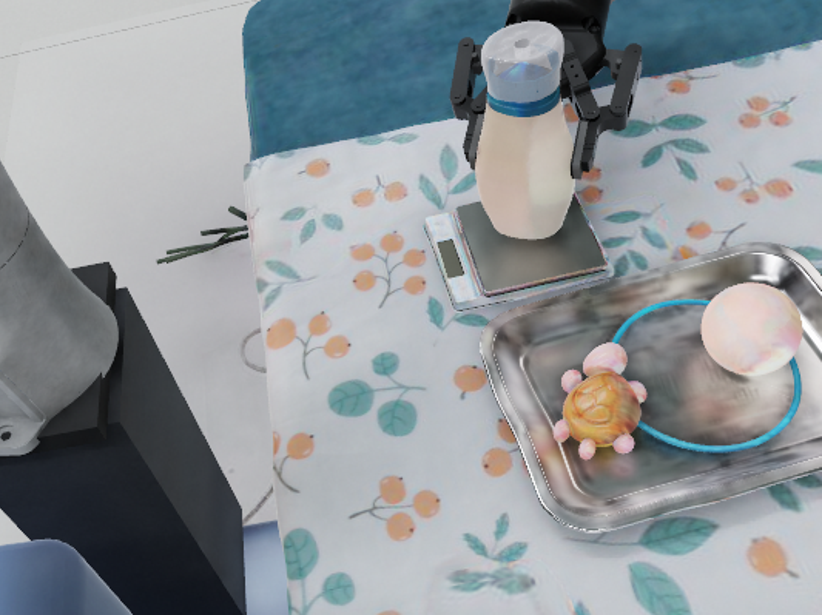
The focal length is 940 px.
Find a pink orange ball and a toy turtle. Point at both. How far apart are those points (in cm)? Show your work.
Pink orange ball: at (731, 338), depth ≈ 62.0 cm
Toy turtle: at (611, 406), depth ≈ 62.5 cm
Offset across the image ≈ 9.0 cm
Depth offset = 62.5 - 62.0 = 0.5 cm
Distance = √(offset across the image² + depth offset²) = √(9.0² + 0.5²) = 9.0 cm
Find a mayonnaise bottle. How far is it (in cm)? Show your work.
Location: (537, 194)
Edges: (475, 165), (570, 161)
Span in pixels = √((570 - 475)² + (165 - 161)²) = 95 px
Real span ≈ 6.8 cm
Distance = focal length × real span / span in pixels = 940 × 6.8 / 95 = 67.3 cm
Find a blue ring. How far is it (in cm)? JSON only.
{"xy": [683, 446], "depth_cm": 62.7}
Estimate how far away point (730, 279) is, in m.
0.706
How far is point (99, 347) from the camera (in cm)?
73.7
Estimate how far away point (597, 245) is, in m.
0.734
